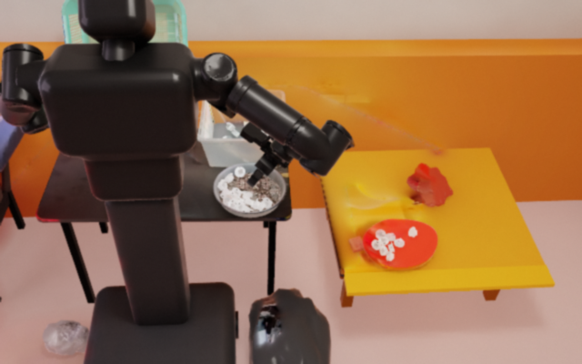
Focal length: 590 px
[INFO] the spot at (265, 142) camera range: 5.7 ft.
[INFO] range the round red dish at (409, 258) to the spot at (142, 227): 3.0 ft.
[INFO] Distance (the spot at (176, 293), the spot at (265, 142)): 1.8 ft.
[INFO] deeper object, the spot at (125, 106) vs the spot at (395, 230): The spot at (395, 230).
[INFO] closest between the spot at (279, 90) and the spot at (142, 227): The spot at (142, 227).
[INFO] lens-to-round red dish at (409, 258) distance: 6.6 ft.
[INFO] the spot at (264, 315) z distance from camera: 6.5 ft.
